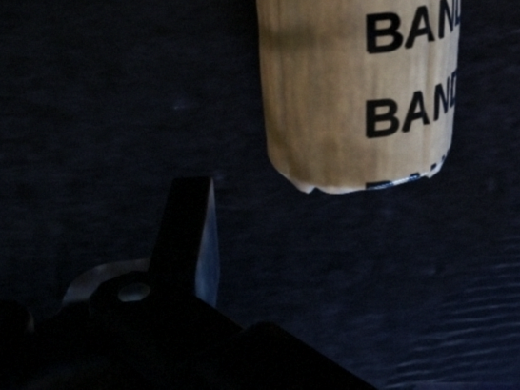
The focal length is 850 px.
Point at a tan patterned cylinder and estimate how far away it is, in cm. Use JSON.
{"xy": [378, 61], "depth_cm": 19.5}
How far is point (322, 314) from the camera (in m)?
0.28
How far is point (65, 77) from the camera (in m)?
0.24
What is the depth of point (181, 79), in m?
0.24
